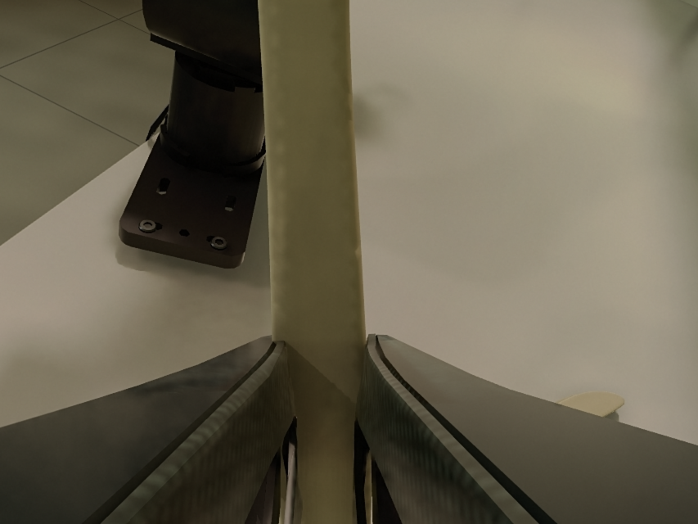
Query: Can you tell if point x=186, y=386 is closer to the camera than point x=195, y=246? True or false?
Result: true
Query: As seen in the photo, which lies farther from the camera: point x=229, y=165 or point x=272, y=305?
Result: point x=229, y=165
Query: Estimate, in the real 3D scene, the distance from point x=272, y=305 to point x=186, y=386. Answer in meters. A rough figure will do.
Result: 0.03 m
